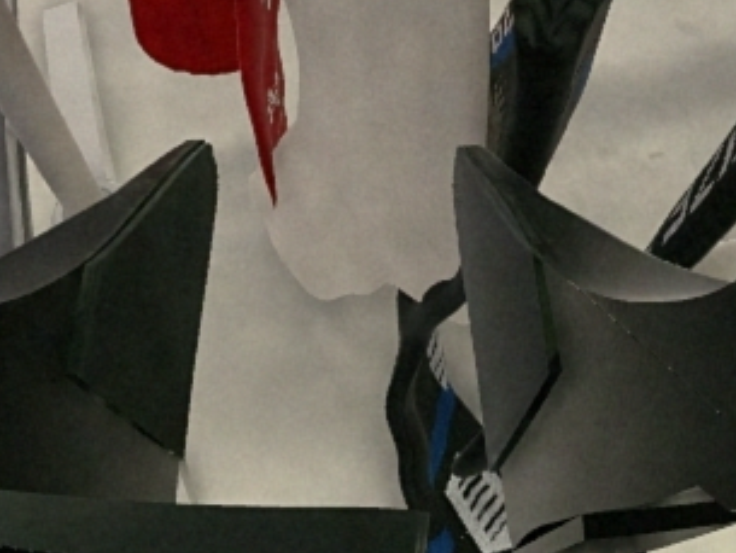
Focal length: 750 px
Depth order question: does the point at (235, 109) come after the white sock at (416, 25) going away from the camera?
Yes.
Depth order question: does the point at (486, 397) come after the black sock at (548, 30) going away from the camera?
Yes.
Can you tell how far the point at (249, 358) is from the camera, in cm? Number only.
39.9
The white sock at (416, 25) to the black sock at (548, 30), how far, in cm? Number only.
6.1
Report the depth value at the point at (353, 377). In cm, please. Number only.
39.6
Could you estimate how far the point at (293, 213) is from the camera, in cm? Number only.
31.0
